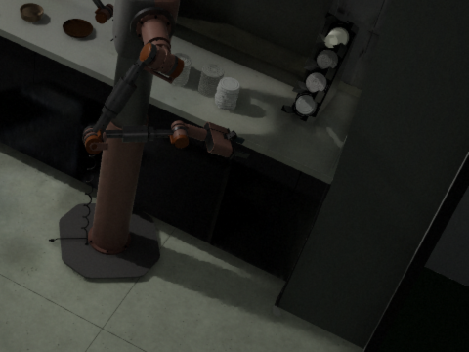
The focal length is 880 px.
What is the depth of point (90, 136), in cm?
310.9
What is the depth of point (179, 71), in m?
3.09
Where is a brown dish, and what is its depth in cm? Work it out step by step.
Position in the image: (68, 26)
Edge pixels: (62, 28), (92, 28)
Size in the image = 92 - 62 = 30 px
Physical size ~ 14.3 cm
Depth = focal length * physical size / size in the image = 880 * 14.3 / 30 = 419.5 cm
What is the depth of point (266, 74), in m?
4.12
